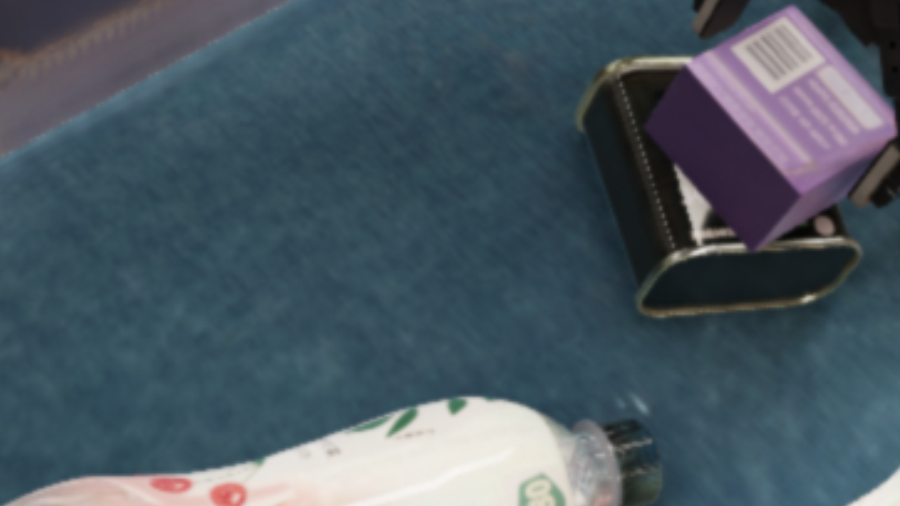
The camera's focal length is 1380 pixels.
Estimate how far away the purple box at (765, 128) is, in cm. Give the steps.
Real size ~ 7.9 cm
Opposite edges: (696, 188), (846, 59)
Size in pixels = sqrt((846 - 696)**2 + (188 - 59)**2) = 198 px
Distance = focal length * real size / size in pixels = 1380 * 7.9 / 198 = 55.1 cm
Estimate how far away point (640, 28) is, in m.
0.661
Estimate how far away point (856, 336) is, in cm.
58.6
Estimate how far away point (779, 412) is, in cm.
54.8
